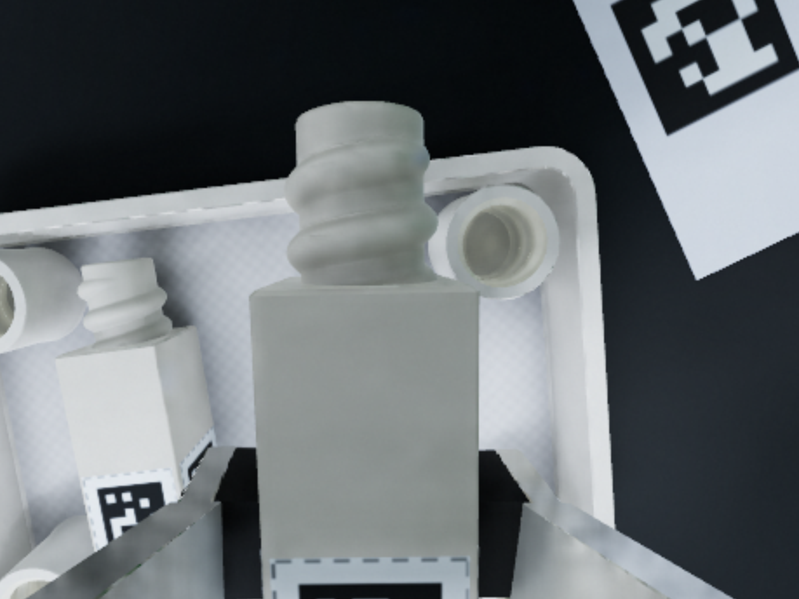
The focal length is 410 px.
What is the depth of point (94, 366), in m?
0.118
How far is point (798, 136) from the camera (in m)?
0.141
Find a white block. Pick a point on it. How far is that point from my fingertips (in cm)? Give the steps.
Where the fingertips would meet: pixel (367, 492), depth ≈ 7.8 cm
White block: pixel (387, 331), depth ≈ 5.3 cm
Ahead = object depth − fingertip depth = 5.3 − 7.8 = -2.5 cm
Right of the fingertips ≈ 0.2 cm
Down from the fingertips ≈ -3.2 cm
Straight-line distance = √(ahead² + right² + down²) = √((-2.5)² + 0.2² + (-3.2)²) = 4.1 cm
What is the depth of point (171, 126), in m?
0.147
